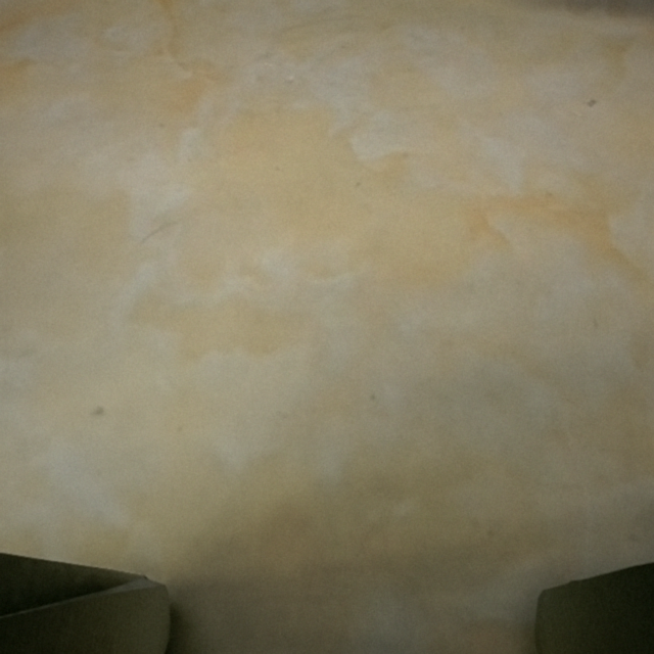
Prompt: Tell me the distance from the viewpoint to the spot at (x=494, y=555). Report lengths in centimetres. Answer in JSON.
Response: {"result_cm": 10.5}

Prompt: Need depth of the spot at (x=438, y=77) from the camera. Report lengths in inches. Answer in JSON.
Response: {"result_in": 6.9}

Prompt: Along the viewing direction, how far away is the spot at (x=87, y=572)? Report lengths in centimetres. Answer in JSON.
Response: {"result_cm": 7.0}

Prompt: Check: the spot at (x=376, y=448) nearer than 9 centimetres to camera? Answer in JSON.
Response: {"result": false}

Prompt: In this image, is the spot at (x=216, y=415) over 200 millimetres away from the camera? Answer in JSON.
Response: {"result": false}

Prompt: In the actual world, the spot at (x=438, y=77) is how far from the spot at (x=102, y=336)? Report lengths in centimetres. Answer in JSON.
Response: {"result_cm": 12.5}

